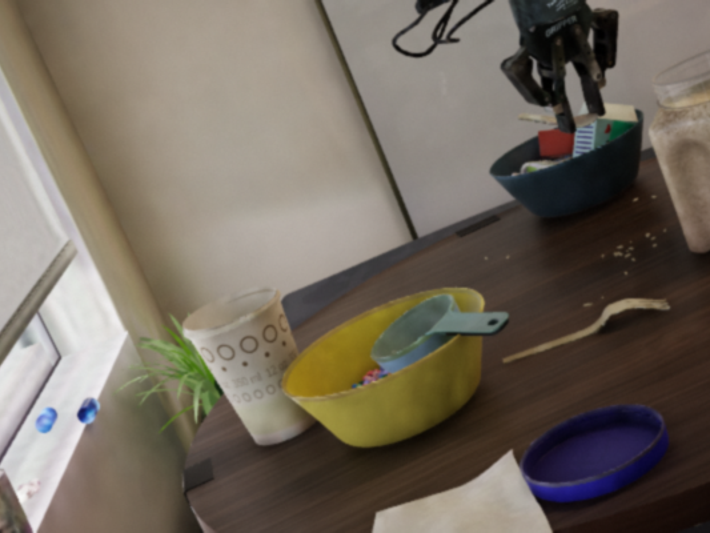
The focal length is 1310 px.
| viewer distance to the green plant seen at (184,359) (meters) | 2.47 |
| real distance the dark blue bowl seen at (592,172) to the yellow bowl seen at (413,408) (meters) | 0.46 |
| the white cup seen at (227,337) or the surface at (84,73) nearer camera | white cup seen at (227,337) |
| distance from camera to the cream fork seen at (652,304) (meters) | 1.05 |
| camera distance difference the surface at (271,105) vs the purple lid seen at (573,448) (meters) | 1.90 |
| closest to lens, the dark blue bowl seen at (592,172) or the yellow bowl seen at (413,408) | yellow bowl |
